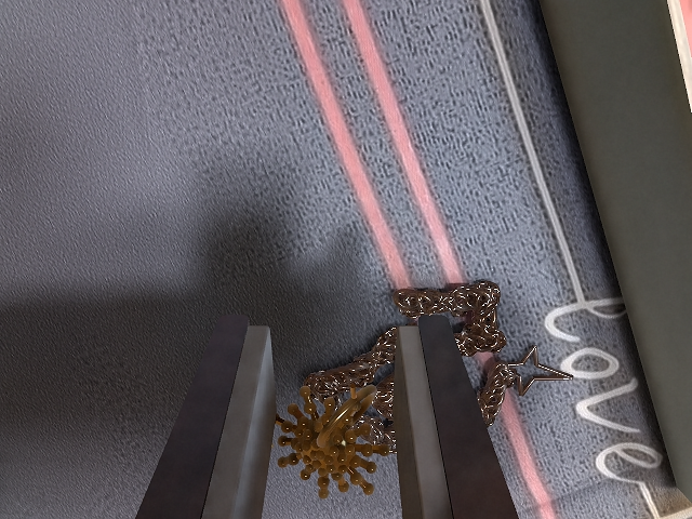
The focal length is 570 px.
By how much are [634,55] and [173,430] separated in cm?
11.1

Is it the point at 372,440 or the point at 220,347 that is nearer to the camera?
the point at 220,347

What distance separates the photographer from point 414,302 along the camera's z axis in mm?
164

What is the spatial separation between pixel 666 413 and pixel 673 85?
0.347ft

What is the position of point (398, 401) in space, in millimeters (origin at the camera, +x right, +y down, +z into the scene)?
(7, 20, 80)

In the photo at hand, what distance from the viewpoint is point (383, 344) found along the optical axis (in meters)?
0.164

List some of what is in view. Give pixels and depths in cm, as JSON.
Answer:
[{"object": "gold starburst jewelry", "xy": [317, 448], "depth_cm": 8.6}]

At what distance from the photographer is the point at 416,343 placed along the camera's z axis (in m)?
0.078

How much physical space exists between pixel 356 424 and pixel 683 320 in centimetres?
9.1

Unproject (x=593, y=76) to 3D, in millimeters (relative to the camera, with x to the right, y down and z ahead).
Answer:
(59, -44, 135)

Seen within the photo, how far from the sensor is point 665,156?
0.117 metres

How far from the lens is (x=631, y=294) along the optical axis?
161mm

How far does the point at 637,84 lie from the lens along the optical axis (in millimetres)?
118

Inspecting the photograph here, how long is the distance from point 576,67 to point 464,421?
111 millimetres

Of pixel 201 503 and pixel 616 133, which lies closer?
pixel 201 503

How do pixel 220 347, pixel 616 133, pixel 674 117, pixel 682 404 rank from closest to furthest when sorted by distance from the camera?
pixel 220 347, pixel 674 117, pixel 616 133, pixel 682 404

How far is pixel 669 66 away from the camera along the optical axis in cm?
10.5

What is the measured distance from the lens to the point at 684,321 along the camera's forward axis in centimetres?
13.6
